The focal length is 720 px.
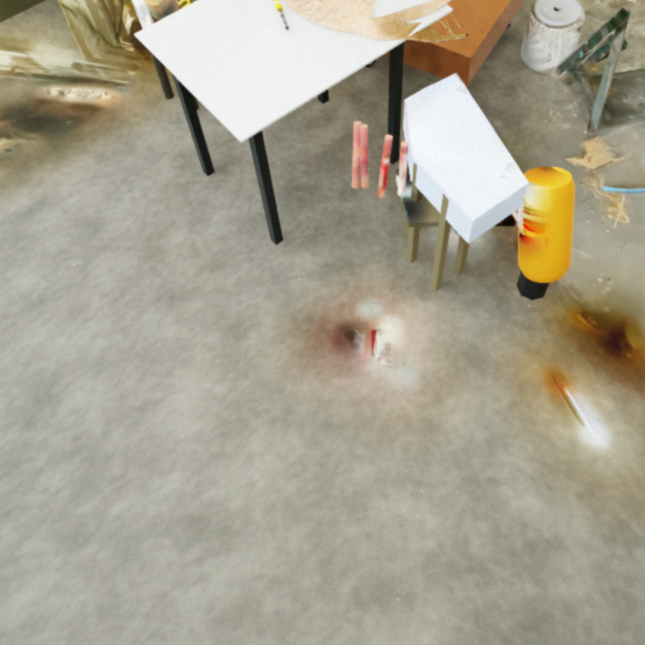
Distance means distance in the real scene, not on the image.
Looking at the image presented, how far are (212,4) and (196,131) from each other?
48.2 cm

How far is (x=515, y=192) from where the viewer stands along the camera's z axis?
7.187 feet

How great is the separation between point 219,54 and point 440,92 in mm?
738

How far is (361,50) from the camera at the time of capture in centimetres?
236.5

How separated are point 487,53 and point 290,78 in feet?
3.760

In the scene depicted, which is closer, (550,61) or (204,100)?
(204,100)

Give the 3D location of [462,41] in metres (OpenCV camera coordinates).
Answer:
(0.570, -1.151, 2.891)

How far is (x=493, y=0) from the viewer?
118.05 inches

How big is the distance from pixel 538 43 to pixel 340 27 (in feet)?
3.802

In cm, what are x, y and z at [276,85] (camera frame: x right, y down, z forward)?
(-14.4, -75.9, 230.8)

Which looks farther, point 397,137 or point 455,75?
point 397,137

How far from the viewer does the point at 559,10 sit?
3.048 metres

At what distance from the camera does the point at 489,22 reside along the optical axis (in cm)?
293.6

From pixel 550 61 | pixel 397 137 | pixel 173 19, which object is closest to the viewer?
pixel 173 19

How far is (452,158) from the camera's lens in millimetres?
2263

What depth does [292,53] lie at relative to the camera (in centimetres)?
237.4

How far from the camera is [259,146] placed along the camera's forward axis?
2374 mm

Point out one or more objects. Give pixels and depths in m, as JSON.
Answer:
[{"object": "white rectangular block", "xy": [477, 149], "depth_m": 2.275}, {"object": "white tapered cylinder", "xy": [560, 32], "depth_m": 3.022}]
